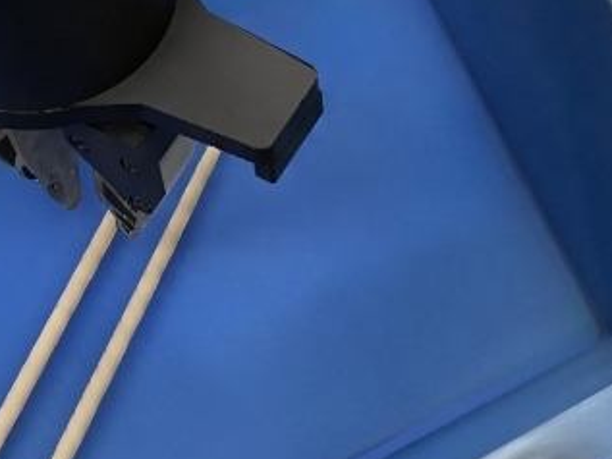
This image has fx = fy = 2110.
How far is the pale wooden stick at (111,363) from where the picture was taken?
About 60.7cm from the camera.

How far is point (199,363) from where the picture was taken?
About 61.5cm from the camera.

How far is point (427,413) from where the picture was taken?
About 61.9cm from the camera.

How far is point (470,294) from where the picture was taken?
About 62.6cm from the camera.

How far is point (219,161) from where the picture was taken?
About 62.6cm from the camera.

How far is point (103,60) from where the picture was taken?
About 48.2cm from the camera.

Estimate, in the real 3D scene, the distance from point (103,60) to point (427,413).
approx 18.4cm

As seen in the photo, which lies farther from the camera: point (219,242) or point (95,43)?
Point (219,242), it's more distant.

